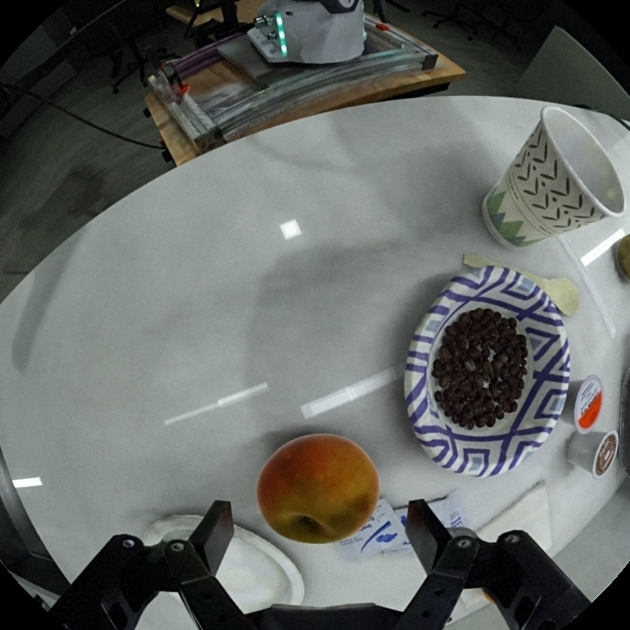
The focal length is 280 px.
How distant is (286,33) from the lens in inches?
9.26

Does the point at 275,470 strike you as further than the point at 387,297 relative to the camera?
No

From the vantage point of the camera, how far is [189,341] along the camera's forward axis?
19.3 cm

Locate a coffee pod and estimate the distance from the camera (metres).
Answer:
[595,450], 0.133 metres

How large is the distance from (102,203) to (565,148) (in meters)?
1.834

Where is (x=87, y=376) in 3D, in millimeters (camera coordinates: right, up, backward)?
(-210, -57, -189)

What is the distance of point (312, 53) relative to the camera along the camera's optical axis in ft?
0.875

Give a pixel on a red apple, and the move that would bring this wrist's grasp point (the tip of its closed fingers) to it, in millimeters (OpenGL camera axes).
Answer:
(330, 492), offset (5, 10, 0)

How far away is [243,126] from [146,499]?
453 mm

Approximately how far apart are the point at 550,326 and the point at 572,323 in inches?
3.22

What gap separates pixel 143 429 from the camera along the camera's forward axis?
0.602 feet

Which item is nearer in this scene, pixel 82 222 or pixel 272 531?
pixel 272 531

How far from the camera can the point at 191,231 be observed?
206 mm

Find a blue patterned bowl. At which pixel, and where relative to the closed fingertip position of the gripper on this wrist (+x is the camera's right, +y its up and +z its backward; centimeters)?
[543,404], offset (18.0, 2.9, -4.0)

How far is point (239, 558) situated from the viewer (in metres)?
0.166

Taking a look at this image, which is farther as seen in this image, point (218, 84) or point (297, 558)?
point (218, 84)

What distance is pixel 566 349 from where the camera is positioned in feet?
0.502

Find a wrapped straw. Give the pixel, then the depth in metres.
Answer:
(568,244), 0.204 metres

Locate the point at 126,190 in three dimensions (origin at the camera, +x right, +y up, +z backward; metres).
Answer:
(-1.045, 0.690, -1.172)

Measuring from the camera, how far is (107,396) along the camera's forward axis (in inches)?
7.36

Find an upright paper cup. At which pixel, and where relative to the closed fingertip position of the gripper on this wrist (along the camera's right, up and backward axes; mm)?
(544, 177), offset (142, 186, 3)

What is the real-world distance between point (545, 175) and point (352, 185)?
15.0 cm
